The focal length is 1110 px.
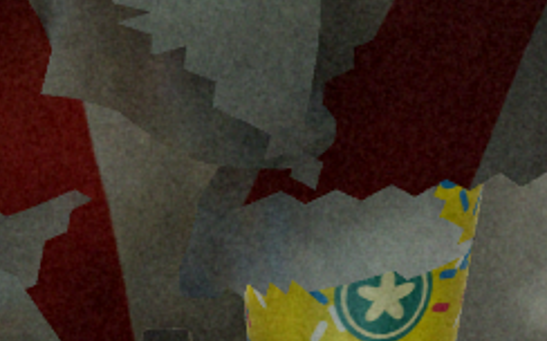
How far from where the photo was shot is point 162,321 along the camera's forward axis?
21.2cm

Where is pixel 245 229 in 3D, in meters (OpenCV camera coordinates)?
(-0.004, 0.008, 0.145)

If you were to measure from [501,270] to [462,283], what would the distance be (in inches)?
1.82

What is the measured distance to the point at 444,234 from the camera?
0.156 meters

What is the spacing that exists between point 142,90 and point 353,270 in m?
0.046

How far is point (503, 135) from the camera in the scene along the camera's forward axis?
0.425 feet

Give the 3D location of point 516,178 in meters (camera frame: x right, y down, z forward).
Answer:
(0.028, 0.001, 0.131)

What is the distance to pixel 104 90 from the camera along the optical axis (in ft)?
0.406

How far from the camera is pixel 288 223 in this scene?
14.4 cm

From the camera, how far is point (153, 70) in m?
0.120

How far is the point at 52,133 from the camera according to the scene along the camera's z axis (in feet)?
0.659

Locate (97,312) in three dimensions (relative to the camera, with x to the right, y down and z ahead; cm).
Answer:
(-3.3, 2.7, 20.8)

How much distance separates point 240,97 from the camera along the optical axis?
10.3 cm

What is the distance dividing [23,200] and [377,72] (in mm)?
98

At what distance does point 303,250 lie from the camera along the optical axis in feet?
0.485
